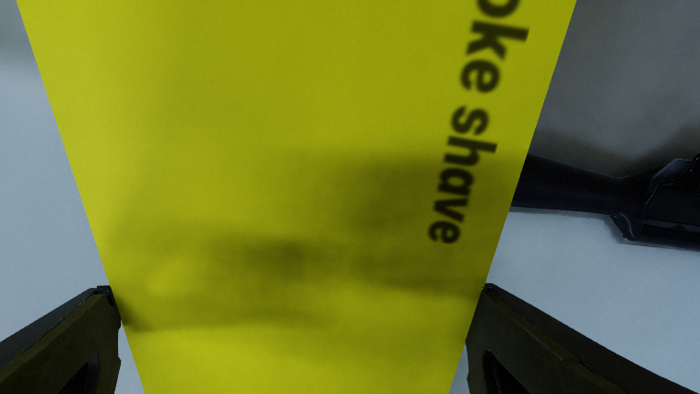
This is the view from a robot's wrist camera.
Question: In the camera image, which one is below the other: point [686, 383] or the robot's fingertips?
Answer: point [686, 383]

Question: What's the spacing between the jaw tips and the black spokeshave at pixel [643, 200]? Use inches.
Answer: 7.4 in

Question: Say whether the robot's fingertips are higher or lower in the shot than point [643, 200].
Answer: lower

